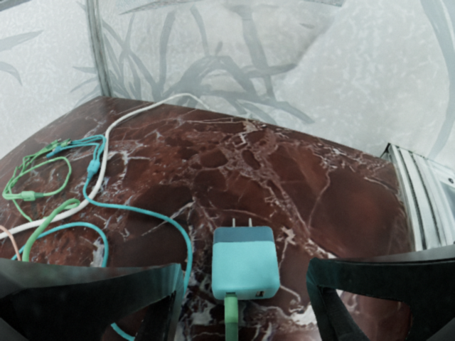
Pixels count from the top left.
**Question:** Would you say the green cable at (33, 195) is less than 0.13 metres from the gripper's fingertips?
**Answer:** No.

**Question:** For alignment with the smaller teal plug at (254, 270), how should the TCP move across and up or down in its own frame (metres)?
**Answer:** The gripper should go 0.008 metres to the right and 0.011 metres down.

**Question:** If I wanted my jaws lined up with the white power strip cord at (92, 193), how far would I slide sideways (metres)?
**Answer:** I'd say 0.153 metres to the left.

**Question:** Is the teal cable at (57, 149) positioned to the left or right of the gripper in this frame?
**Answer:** Should be left.

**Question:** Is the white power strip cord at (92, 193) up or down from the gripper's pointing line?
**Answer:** In the gripper's own frame, the vertical direction toward the white power strip cord at (92, 193) is up.

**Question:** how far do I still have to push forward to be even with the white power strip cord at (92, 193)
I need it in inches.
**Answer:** Still 4.2 inches.

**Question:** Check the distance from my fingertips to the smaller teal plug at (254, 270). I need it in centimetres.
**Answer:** 3.3 centimetres, roughly.

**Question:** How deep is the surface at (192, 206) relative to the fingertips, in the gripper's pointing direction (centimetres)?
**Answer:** Approx. 10.5 centimetres.

